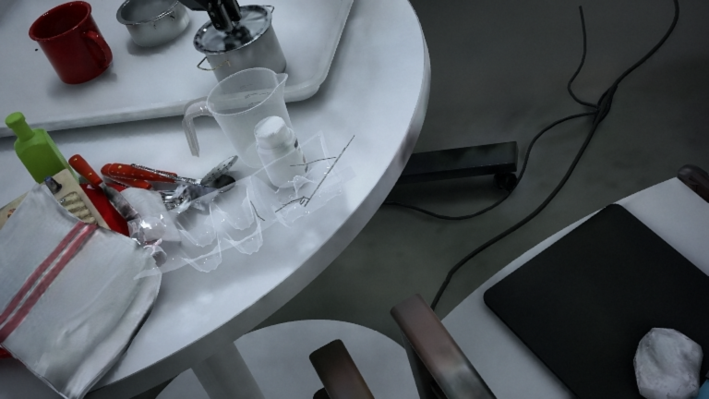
the red mug at (58, 26) max extent (cm)	11.6
lens-to-white towel at (78, 308) distance (cm)	99.2
spatial distance the red mug at (58, 26) to the white jar at (285, 147) (cm)	52.3
width across the red mug at (58, 26) (cm)	8.1
the white jar at (285, 147) camera distance (cm)	108.6
